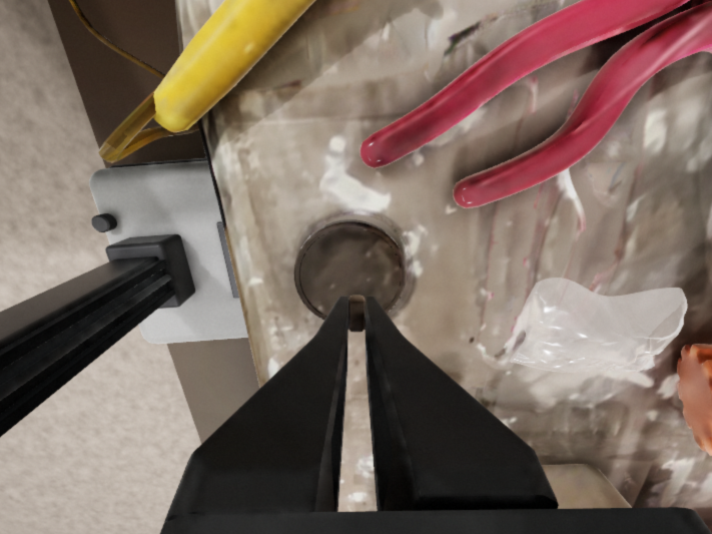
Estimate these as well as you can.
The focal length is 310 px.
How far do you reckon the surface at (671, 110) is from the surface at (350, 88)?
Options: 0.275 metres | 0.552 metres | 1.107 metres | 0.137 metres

0.137 metres

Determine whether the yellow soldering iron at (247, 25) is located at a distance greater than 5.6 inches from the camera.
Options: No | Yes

No

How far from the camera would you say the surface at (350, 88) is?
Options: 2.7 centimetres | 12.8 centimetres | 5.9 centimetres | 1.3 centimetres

12.8 centimetres

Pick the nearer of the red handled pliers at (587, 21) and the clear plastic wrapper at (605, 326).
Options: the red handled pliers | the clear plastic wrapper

the red handled pliers

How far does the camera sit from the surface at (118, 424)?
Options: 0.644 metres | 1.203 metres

1.203 metres

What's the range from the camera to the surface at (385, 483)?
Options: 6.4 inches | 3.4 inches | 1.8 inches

3.4 inches

